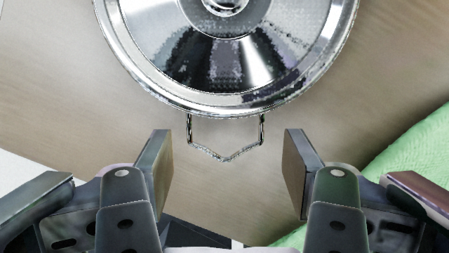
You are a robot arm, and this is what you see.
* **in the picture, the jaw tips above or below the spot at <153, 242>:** above
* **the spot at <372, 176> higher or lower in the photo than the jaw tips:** lower
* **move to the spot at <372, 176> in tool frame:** 7 centimeters to the right / 2 centimeters down / 1 centimeter forward
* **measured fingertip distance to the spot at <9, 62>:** 12 centimeters
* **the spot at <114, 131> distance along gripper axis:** 3 centimeters
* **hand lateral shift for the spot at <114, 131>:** 6 centimeters to the left
